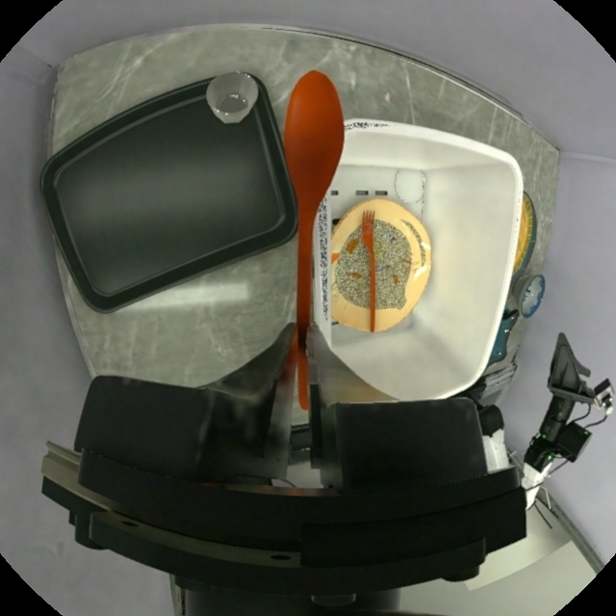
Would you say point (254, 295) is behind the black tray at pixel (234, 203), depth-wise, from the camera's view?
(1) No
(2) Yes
(2)

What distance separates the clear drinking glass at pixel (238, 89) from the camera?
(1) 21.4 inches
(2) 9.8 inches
(2)

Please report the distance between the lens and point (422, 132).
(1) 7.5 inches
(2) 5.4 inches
(1)

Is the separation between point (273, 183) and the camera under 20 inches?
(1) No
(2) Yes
(2)

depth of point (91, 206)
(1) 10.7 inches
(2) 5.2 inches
(1)

